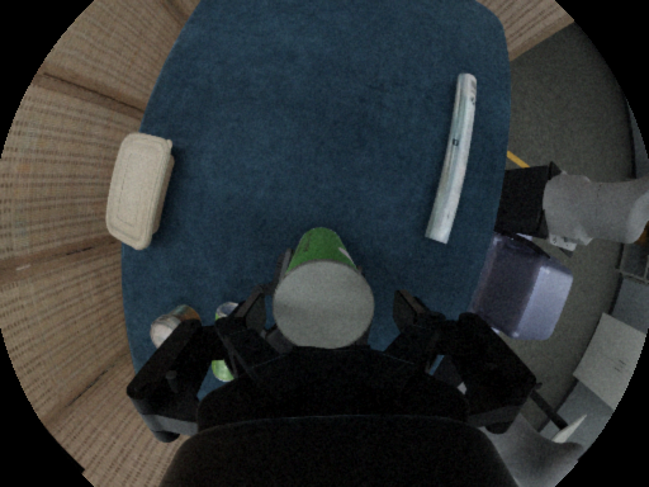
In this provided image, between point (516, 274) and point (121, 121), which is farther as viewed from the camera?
point (121, 121)

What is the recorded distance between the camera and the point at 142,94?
527 millimetres

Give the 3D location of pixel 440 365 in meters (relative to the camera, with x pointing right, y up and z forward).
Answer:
(0.313, -0.330, 0.509)

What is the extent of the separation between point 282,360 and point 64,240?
0.84 m

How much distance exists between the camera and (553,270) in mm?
336

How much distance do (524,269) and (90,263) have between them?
50.34 inches

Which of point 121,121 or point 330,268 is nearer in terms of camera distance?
point 330,268

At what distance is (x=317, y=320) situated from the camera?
15.2 cm

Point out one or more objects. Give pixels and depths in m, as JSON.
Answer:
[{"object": "long roll", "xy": [449, 176], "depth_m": 0.302}]

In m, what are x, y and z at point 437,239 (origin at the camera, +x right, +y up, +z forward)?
(0.168, 0.007, 0.314)

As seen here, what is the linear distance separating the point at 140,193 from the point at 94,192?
0.51 meters

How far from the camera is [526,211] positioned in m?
0.38

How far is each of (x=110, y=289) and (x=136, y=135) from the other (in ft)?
2.39

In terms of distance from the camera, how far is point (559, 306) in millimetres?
353

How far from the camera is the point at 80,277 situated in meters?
0.46

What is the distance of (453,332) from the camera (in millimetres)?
92

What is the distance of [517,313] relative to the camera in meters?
0.38

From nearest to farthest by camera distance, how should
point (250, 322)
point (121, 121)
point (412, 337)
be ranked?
point (412, 337)
point (250, 322)
point (121, 121)
